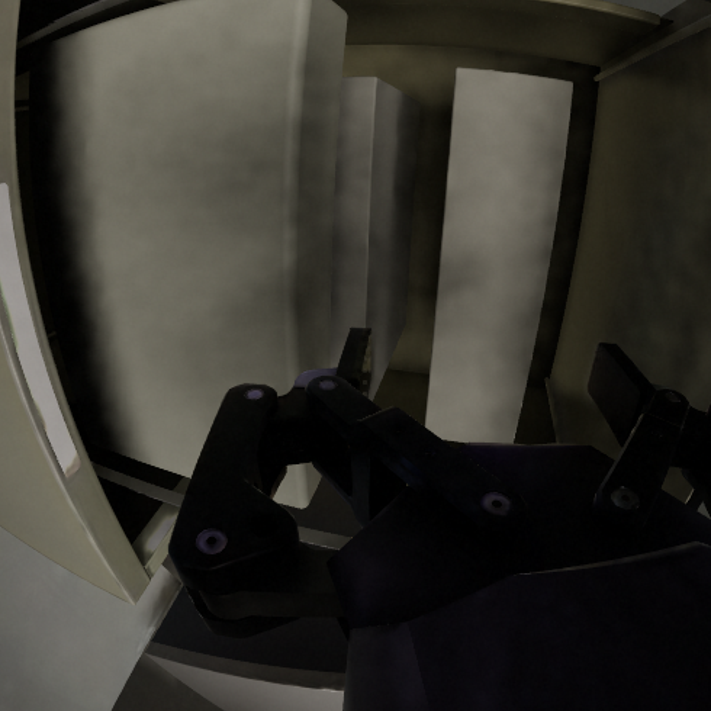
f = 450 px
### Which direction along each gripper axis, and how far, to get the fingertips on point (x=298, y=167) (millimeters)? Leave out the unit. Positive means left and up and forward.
[77, 67, 42]

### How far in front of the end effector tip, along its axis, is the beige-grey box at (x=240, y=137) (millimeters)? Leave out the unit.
42

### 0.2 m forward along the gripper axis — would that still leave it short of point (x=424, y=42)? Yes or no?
yes

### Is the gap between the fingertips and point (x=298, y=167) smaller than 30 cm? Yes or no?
yes

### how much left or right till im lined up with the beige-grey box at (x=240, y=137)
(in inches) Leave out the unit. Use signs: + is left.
4.1

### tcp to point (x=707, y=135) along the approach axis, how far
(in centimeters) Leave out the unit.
1.6

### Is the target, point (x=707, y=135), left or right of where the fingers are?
right

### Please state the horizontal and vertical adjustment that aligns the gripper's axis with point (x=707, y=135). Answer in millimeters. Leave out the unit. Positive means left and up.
[-99, 92]

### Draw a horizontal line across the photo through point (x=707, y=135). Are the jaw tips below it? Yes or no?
yes

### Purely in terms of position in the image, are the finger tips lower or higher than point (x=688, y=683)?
higher

